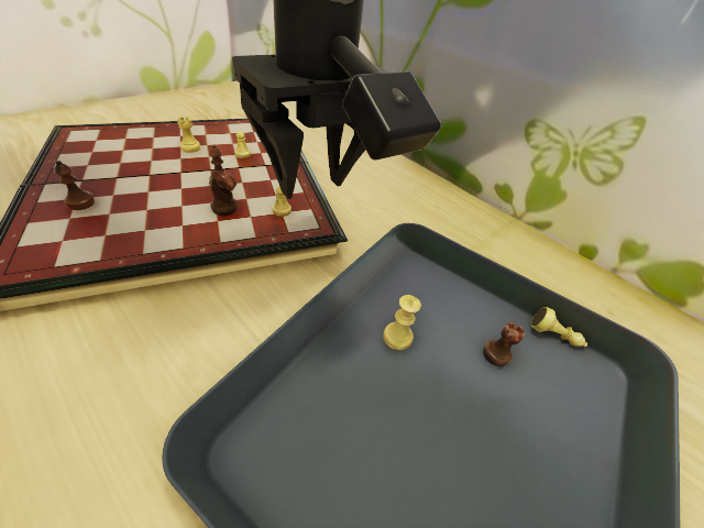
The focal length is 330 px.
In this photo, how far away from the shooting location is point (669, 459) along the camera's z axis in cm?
23.4

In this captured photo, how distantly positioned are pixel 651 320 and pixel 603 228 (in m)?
0.11

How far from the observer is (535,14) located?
347mm

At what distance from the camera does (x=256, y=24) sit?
0.70m

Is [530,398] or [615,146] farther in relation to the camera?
[615,146]

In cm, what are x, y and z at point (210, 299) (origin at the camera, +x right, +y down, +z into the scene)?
(-13.5, 3.4, 32.0)

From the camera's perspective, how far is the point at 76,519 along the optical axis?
198 mm

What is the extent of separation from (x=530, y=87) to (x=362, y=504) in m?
0.44

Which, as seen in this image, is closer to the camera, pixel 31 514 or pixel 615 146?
pixel 31 514

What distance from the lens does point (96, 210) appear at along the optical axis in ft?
1.15

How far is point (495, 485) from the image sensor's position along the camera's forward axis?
23.2cm

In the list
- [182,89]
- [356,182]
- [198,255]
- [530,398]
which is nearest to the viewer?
[530,398]

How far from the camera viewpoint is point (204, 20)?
0.64 metres

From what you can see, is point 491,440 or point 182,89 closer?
point 491,440

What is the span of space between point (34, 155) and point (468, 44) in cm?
59.2

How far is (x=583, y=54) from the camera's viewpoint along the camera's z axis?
1.111 feet

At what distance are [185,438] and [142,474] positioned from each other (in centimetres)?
3.8

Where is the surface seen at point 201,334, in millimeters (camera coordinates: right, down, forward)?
(-132, 62, 293)

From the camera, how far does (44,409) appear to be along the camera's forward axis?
9.36 inches

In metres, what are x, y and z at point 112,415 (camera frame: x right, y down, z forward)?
(-0.172, 0.109, 0.240)

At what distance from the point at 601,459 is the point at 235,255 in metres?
0.35

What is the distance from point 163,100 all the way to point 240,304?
0.53 m

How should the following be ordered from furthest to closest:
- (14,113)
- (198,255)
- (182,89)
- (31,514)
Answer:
1. (182,89)
2. (14,113)
3. (198,255)
4. (31,514)
